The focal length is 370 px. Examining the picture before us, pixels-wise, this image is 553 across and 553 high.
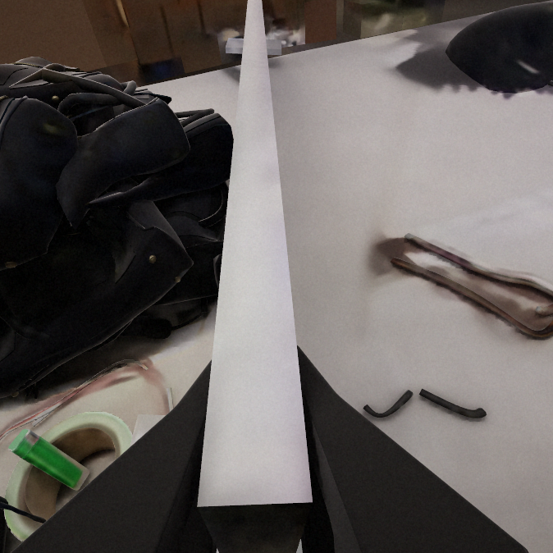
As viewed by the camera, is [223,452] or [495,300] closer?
[223,452]

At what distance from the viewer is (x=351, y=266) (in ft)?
1.843

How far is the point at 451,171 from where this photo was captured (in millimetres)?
730

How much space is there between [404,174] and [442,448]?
0.542 m

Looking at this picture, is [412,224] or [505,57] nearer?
[412,224]

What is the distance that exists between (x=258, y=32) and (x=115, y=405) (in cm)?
41.8

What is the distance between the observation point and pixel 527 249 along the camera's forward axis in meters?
0.550

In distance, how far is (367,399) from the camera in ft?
1.321

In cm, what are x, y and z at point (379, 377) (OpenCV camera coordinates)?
(11.8, 11.6, 42.1)

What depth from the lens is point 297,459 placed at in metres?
0.063

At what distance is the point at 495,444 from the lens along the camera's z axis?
357 mm

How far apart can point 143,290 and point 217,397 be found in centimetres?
37.1

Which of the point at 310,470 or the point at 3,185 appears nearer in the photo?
the point at 310,470

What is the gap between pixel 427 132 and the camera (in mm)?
866

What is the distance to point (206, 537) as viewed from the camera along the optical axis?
0.085 m

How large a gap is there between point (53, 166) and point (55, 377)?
0.845 ft

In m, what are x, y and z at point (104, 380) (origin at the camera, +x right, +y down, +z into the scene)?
(-0.213, 0.129, 0.453)
